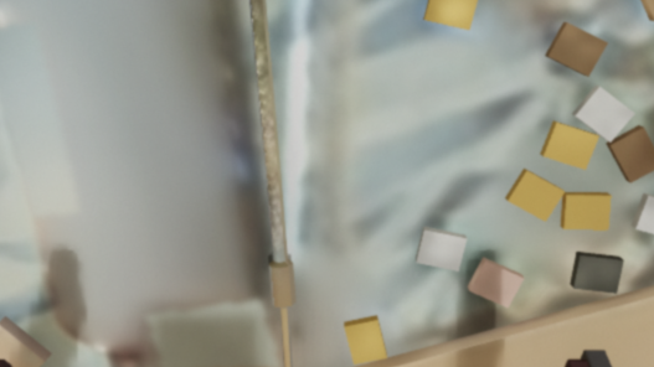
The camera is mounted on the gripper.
Query: Wider than 2.8 centimetres? I mean the loose chip @ 587,212.
Result: No
